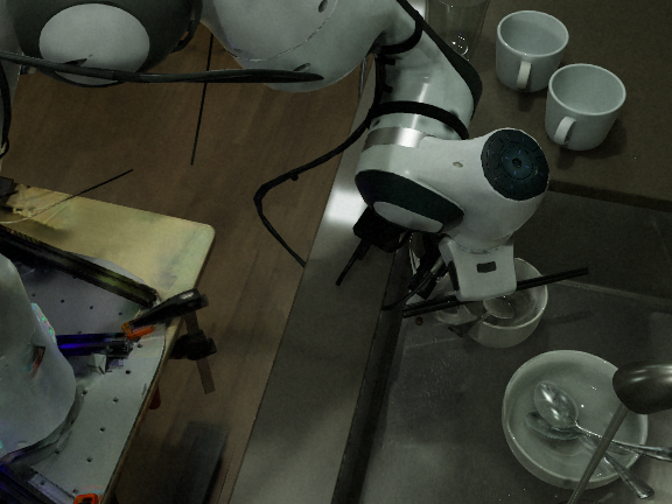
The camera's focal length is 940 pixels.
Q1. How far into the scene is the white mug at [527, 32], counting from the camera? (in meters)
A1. 1.230

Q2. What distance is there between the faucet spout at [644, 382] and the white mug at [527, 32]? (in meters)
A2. 0.610

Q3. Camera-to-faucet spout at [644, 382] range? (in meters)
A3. 0.766

